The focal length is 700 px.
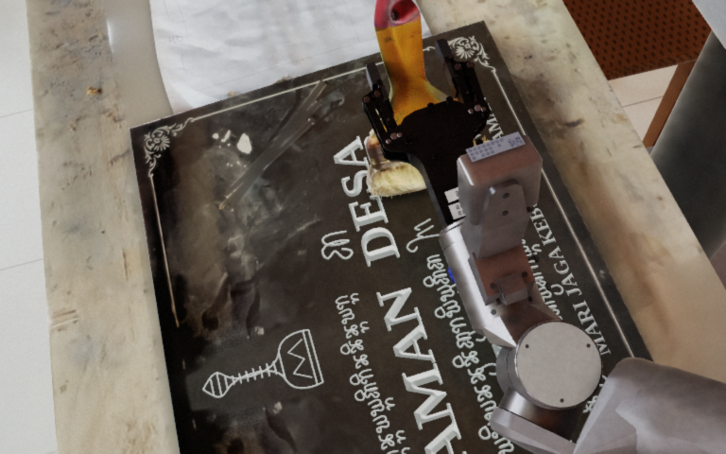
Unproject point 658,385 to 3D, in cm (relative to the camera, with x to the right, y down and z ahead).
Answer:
(18.8, 10.1, 44.5)

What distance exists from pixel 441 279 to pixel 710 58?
12.41 inches

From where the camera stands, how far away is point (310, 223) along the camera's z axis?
2.242 feet

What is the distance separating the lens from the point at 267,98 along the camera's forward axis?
756 mm

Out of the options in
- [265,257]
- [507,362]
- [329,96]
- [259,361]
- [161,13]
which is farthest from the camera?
[161,13]

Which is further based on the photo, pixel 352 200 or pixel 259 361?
pixel 352 200

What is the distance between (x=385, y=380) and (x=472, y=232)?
194 millimetres

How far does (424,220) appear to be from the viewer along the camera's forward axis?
26.46 inches

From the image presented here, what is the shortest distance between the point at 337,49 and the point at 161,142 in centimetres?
22.4

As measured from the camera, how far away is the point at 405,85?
59.5 cm

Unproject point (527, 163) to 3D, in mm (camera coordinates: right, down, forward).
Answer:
(95, -37, 403)

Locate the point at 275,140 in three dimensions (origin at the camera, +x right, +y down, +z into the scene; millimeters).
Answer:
(-92, -91, 731)

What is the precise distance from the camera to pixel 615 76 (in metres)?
1.09

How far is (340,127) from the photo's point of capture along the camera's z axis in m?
0.73

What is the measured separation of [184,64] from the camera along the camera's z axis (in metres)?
0.81

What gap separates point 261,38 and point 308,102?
0.416 ft

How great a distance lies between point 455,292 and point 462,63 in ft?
0.67

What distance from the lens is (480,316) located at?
51.1 cm

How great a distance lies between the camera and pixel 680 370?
0.46 m

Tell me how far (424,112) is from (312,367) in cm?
24.4

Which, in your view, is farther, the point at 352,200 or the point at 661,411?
the point at 352,200

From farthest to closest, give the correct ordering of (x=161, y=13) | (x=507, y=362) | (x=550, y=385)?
(x=161, y=13), (x=507, y=362), (x=550, y=385)
